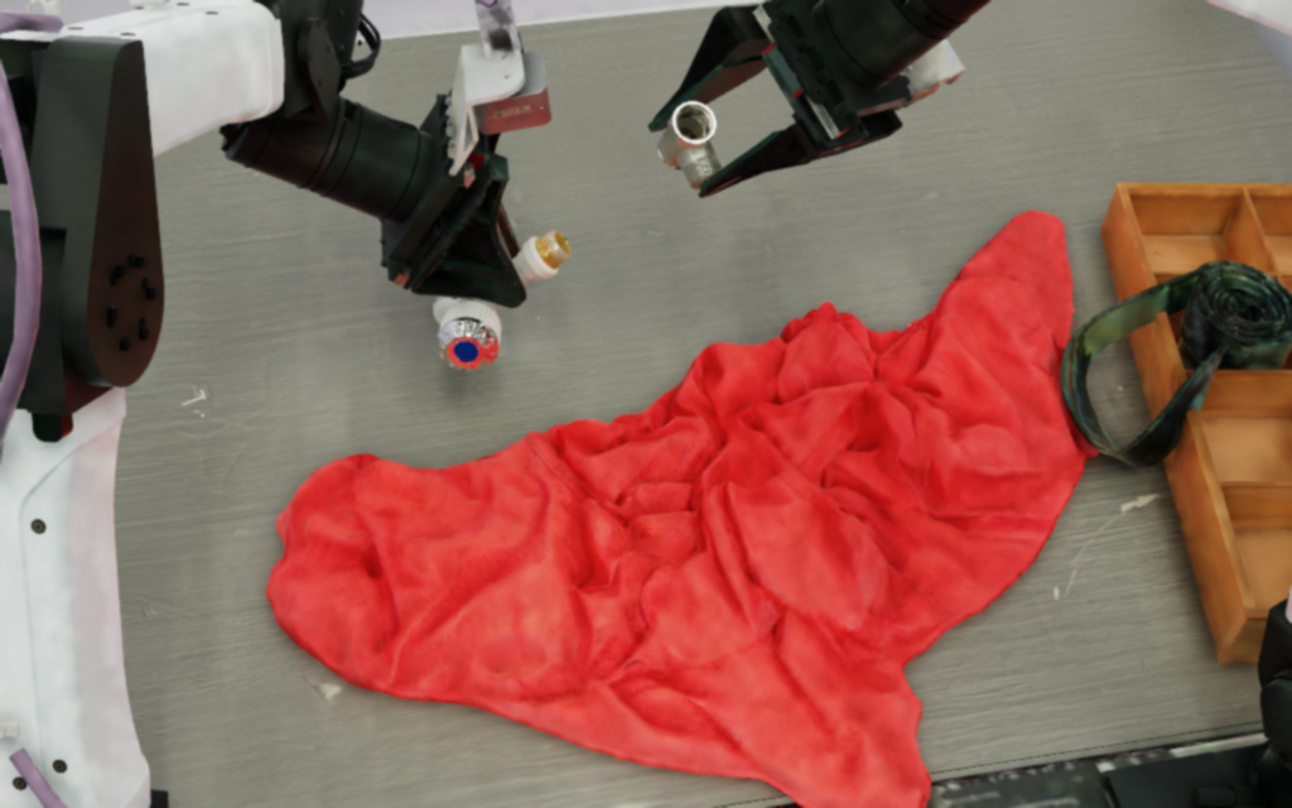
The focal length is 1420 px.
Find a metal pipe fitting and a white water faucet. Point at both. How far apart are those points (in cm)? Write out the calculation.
Metal pipe fitting: pixel (678, 155), depth ~ 79.7 cm
White water faucet: pixel (478, 327), depth ~ 86.5 cm
Difference across the image ~ 15.1 cm
Depth difference = 86.5 - 79.7 = 6.8 cm
Distance = sqrt(difference across the image**2 + depth difference**2) = sqrt(15.1**2 + 6.8**2) = 16.6 cm
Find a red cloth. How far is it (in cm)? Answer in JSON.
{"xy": [751, 493], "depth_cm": 84.3}
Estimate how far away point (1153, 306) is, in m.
0.91
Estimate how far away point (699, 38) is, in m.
1.18
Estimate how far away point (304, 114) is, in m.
0.76
